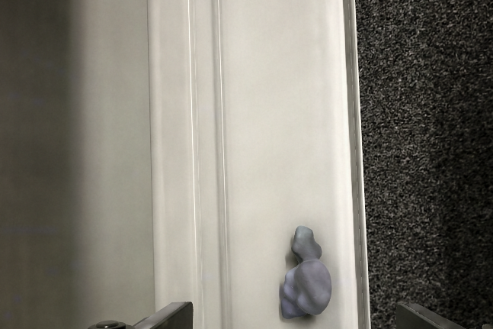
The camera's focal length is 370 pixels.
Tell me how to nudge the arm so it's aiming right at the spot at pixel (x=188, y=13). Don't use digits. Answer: forty-eight millimetres to the left, one hundred thirty-four millimetres up
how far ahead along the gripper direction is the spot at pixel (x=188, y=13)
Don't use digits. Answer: thirty-five millimetres
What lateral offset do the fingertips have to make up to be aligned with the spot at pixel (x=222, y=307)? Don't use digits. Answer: thirty-five millimetres to the left
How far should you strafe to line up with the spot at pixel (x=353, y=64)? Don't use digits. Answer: twenty-nine millimetres to the right
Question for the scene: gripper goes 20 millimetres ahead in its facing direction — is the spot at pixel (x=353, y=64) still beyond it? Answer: yes
